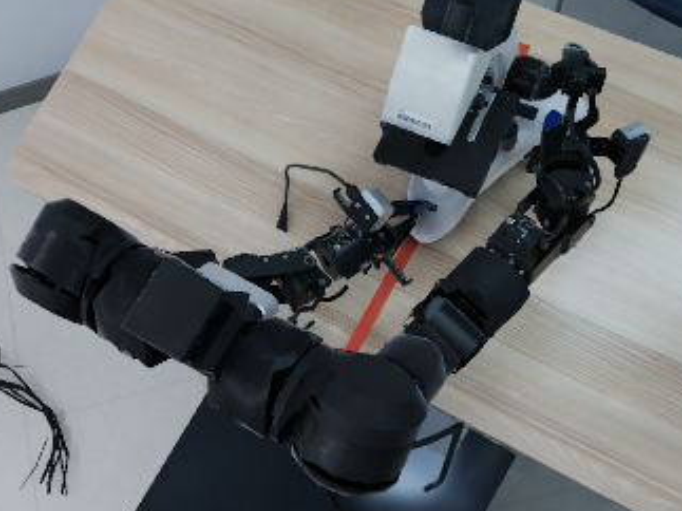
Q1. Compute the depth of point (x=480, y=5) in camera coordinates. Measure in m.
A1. 0.95

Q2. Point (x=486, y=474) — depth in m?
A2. 1.34

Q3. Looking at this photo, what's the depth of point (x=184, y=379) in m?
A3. 2.00

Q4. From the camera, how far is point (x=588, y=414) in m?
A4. 1.13

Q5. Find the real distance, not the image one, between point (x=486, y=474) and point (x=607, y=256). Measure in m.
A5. 0.40

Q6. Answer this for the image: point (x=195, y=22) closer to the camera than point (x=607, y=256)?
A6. No.

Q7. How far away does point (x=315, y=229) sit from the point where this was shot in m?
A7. 1.28

